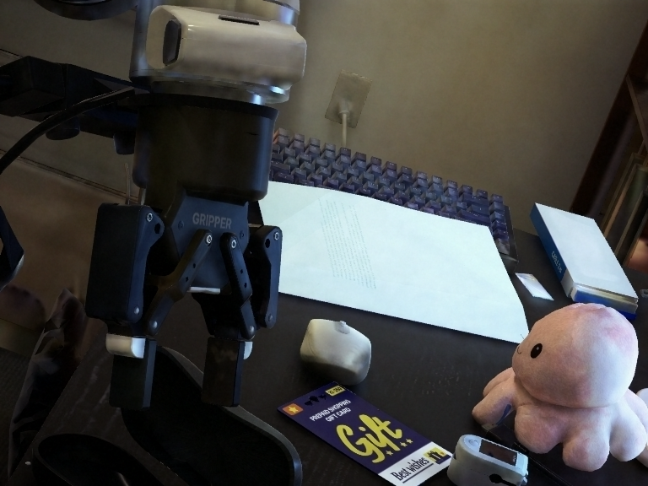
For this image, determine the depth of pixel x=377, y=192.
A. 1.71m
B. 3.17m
A.
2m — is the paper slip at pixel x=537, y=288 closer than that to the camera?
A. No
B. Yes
B.
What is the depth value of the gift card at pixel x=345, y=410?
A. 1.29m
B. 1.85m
A.
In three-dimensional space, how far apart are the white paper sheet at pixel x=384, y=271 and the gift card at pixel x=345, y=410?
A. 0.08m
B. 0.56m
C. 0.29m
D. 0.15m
C.
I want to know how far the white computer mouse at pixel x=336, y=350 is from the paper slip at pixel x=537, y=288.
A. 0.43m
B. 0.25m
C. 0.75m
A.
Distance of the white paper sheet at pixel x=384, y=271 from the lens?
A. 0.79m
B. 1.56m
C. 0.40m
B.
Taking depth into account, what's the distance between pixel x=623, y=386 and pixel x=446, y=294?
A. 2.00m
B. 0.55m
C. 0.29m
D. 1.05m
C.
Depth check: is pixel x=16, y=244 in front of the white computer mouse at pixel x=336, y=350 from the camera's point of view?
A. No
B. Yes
B.
